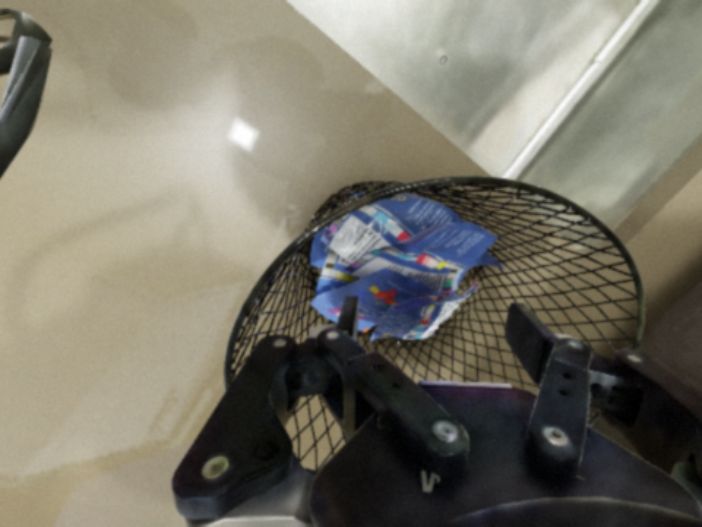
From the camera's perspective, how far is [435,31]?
1.154 feet

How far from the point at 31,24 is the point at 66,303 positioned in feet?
0.683

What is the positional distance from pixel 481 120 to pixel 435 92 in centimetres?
7.5

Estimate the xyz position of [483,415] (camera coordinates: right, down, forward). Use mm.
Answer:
(38, 42, 81)

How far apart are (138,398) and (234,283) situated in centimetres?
13.6

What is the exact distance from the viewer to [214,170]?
0.646 ft

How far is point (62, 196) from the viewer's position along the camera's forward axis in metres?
0.199

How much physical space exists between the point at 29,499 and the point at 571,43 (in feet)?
2.473

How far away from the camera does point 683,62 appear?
0.894ft

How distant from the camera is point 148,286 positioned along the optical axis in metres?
0.227

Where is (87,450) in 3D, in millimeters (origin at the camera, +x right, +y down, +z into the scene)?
(-222, 161, 290)

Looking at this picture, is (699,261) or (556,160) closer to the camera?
(699,261)

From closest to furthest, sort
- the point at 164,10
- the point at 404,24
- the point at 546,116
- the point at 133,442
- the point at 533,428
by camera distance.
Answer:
the point at 533,428 < the point at 164,10 < the point at 133,442 < the point at 404,24 < the point at 546,116

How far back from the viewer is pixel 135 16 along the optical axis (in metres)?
0.164

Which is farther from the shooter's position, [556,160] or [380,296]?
[556,160]

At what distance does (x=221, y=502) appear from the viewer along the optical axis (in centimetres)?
6.4

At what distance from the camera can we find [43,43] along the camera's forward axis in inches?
2.95
